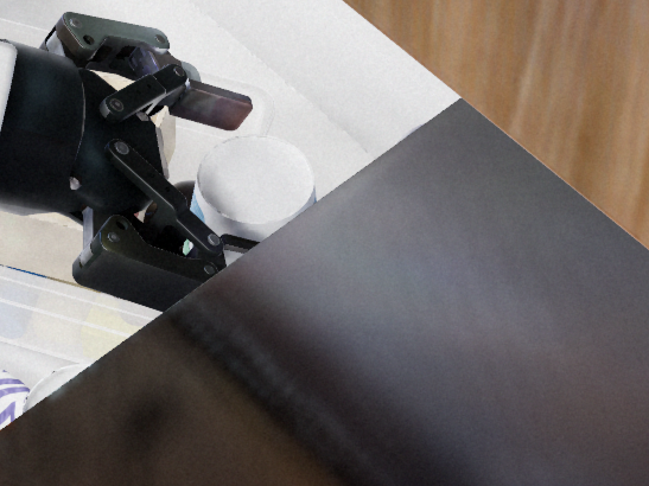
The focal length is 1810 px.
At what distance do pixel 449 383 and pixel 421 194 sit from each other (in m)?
0.091

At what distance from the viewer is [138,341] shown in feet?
2.280

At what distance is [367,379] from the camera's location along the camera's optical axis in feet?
2.261

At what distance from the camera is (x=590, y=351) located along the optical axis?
70.1 centimetres

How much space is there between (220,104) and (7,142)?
15.0cm

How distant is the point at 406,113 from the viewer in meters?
1.261

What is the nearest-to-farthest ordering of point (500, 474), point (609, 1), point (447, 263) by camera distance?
point (609, 1)
point (500, 474)
point (447, 263)

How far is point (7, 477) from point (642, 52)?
29.6 cm

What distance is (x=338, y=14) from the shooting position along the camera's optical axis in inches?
49.75

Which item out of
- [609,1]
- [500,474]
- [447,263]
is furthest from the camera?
[447,263]

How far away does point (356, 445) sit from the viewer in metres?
0.672

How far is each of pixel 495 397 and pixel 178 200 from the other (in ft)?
0.624

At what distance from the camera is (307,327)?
2.303 feet

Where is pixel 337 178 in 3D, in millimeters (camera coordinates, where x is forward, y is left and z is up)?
(1317, -9, 47)

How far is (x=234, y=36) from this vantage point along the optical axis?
4.566 feet

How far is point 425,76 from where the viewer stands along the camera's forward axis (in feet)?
4.044

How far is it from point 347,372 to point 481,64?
0.179 m

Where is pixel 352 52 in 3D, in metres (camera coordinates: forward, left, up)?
(1.271, -0.020, 0.134)

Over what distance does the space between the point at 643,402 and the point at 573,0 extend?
0.772 feet

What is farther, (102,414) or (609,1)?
(102,414)

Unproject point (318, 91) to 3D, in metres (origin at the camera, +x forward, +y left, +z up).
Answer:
(1.340, 0.004, 0.112)

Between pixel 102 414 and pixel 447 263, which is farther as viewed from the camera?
pixel 447 263
